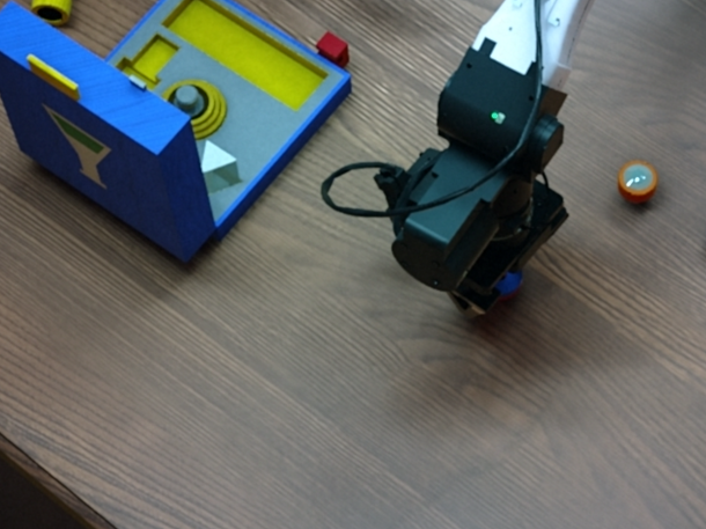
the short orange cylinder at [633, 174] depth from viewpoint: 6.3 ft
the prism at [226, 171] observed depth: 6.3 ft
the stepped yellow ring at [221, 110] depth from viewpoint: 6.5 ft
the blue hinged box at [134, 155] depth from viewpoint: 5.9 ft
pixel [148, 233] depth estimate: 6.3 ft
